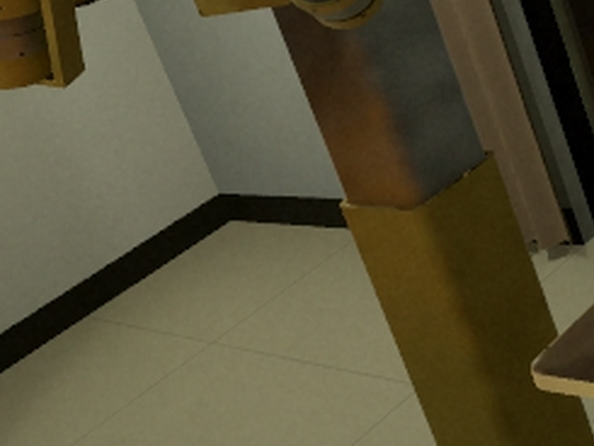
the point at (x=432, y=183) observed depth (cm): 153
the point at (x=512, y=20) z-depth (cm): 280
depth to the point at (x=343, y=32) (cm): 146
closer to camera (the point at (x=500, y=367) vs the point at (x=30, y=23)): point at (x=30, y=23)
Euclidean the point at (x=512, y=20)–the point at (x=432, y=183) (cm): 137
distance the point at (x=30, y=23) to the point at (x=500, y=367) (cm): 77
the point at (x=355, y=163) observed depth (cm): 157
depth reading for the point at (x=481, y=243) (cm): 158
